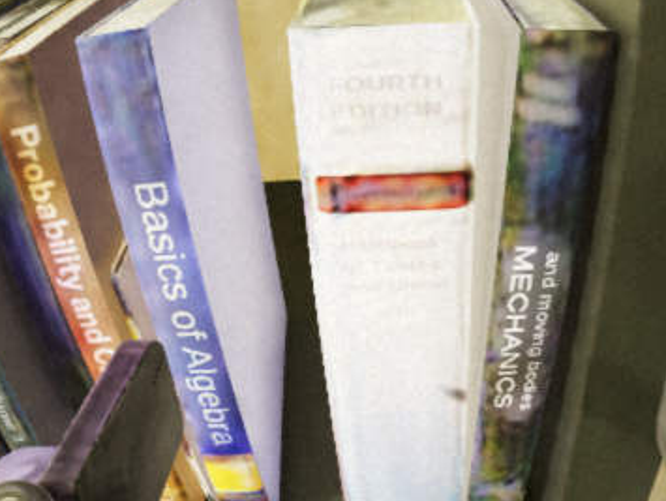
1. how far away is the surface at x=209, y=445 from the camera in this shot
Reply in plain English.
28.5 centimetres or so.
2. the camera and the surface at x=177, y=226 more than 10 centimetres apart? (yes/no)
Yes.
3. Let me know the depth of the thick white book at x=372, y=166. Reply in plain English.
Its depth is about 20.3 centimetres.
